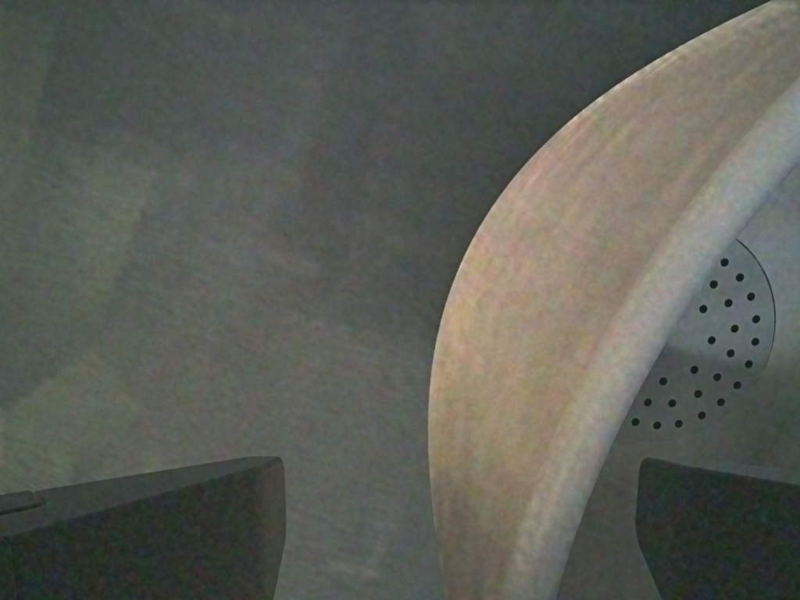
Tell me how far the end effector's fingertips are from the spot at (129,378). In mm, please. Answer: 89 mm
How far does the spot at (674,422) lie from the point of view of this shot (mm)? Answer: 162 mm
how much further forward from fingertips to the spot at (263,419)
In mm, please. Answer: 65 mm
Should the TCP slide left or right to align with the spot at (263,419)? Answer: left
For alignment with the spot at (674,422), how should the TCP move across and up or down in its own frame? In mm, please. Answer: right: 52 mm / down: 19 mm
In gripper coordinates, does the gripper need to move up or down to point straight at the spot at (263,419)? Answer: down
